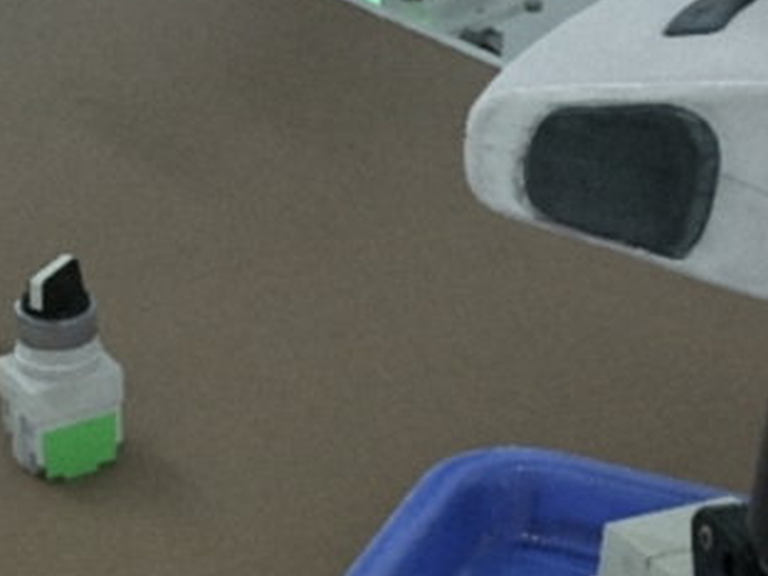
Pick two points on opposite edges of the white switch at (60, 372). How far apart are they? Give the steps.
Actual size: about 7.5 cm
Opposite edges: (60, 254), (60, 474)
Apparent size = 474 - 254 = 220 px
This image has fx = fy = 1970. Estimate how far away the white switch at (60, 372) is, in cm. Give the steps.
Depth = focal length * actual size / apparent size = 1970 * 7.5 / 220 = 67.2 cm
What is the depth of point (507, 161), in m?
0.308
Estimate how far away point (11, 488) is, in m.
0.666
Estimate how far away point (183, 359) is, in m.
0.744
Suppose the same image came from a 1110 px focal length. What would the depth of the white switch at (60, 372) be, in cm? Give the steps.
Depth = focal length * actual size / apparent size = 1110 * 7.5 / 220 = 37.8 cm
